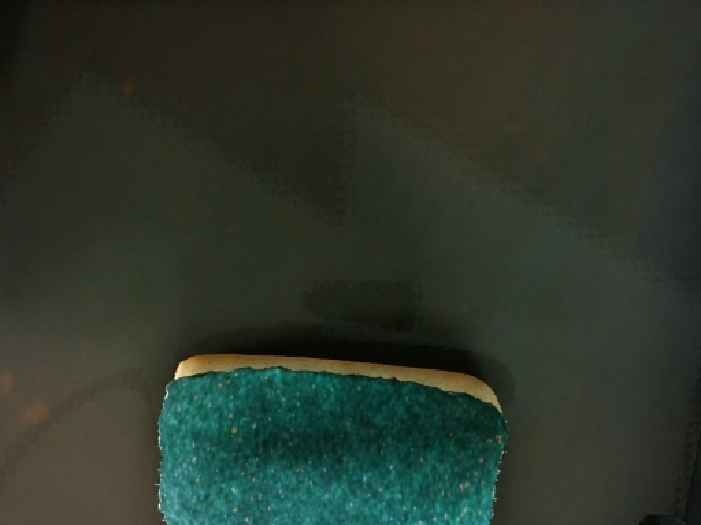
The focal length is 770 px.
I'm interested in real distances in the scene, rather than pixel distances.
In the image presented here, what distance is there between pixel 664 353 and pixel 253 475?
0.254 feet

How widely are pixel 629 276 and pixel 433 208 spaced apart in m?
0.038

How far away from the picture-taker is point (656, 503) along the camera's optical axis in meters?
0.138

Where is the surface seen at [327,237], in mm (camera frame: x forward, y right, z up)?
(141, -4, 5)

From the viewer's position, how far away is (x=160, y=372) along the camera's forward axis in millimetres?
138

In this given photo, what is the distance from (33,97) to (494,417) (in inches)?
3.98

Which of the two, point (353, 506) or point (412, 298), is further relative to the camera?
point (412, 298)

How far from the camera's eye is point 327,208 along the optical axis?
0.466 feet

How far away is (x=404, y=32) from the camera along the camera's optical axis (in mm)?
146

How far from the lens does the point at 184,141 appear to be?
14.3 centimetres

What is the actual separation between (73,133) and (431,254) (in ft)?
0.231

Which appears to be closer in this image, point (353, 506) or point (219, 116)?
point (353, 506)

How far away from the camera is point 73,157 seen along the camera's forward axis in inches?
5.60

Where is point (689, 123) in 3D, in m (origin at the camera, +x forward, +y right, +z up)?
(0.145, 0.064, 0.026)

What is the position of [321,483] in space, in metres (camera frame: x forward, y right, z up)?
(0.116, -0.004, -0.033)

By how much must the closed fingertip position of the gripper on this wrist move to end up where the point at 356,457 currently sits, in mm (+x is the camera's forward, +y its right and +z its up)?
(22, 5, 8)

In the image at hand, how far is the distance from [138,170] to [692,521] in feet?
0.389

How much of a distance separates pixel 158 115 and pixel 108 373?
48 millimetres

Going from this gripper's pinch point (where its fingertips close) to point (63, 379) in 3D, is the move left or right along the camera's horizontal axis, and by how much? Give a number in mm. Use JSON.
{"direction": "left", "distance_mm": 48}

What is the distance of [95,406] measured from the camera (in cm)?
13.8

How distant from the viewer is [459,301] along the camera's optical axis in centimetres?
14.1

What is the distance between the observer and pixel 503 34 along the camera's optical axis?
0.146 meters

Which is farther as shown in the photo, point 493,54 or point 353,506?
point 493,54

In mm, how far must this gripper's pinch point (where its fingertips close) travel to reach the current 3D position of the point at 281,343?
52
